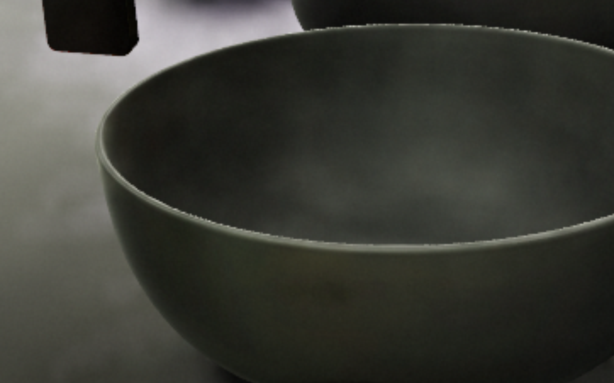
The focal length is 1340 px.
Q1. How far is the black bowl located at column 516, row 260 from where the picture was taken?
[A] 11.6 in
[B] 7.9 in
A1. [A]

Q2. Let me know the depth of point column 426, row 356.
[A] 7.0 in
[B] 12.0 in
[C] 20.7 in
[D] 35.6 in
A2. [B]

Q3. Range to point column 345, row 44?
[A] 32.2 in
[B] 59.3 in
[C] 17.5 in
[D] 9.5 in
A3. [C]

Q4. From the camera, how far is point column 24, row 338?
[A] 15.6 in
[B] 11.0 in
[C] 22.1 in
[D] 31.3 in
A4. [A]

Q5. What distance is point column 194, row 178 from the camera at?
[A] 16.4 in
[B] 24.6 in
A5. [A]

